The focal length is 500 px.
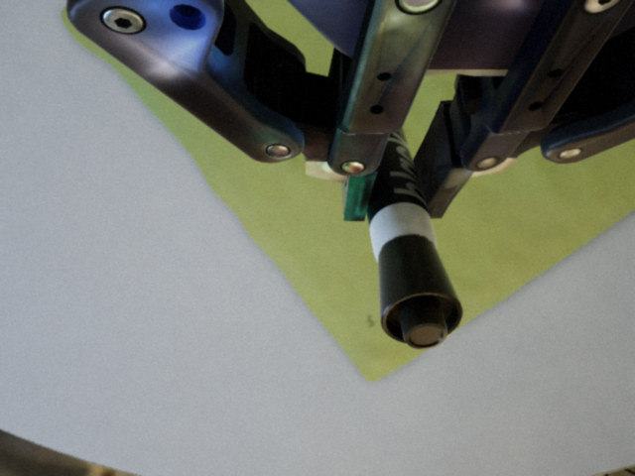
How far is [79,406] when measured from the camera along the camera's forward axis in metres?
0.451

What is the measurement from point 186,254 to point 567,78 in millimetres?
345

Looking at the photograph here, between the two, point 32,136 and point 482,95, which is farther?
point 32,136

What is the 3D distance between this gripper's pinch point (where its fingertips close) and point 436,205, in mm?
20

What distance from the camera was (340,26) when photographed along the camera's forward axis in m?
0.083

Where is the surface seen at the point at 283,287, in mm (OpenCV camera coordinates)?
(-27, 38, 395)

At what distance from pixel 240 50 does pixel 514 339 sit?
13.64 inches

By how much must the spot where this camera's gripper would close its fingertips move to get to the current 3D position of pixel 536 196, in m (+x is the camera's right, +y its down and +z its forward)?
(0.128, -0.013, 0.180)

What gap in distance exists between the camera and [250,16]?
0.356 ft

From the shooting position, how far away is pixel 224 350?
1.369 feet

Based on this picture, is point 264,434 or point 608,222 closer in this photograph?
point 608,222

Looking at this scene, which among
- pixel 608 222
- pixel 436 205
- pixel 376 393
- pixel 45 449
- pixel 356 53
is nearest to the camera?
pixel 356 53

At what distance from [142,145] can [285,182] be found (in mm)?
112

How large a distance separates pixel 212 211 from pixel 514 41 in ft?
1.046

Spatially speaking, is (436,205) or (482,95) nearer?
(482,95)

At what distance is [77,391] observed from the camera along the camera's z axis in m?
0.447

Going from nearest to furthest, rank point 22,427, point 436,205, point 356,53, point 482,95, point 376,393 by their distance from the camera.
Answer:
point 356,53 → point 482,95 → point 436,205 → point 376,393 → point 22,427

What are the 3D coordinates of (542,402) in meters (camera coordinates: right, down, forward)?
(0.176, 0.129, 0.396)

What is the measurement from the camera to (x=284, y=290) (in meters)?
0.396

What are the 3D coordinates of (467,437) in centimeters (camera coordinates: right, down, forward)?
(12.3, 16.3, 41.2)

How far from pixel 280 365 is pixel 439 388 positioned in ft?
0.424

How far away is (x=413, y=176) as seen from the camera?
0.513 feet

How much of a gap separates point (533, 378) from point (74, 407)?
391 mm

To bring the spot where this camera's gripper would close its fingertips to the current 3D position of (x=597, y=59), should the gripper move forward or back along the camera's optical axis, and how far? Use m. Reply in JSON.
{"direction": "back", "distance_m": 0.047}

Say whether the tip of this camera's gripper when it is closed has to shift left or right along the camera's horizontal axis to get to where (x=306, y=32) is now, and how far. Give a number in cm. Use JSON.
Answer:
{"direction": "left", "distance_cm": 3.2}

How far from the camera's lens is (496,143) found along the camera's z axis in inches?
4.52

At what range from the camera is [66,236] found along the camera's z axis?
1.332 feet
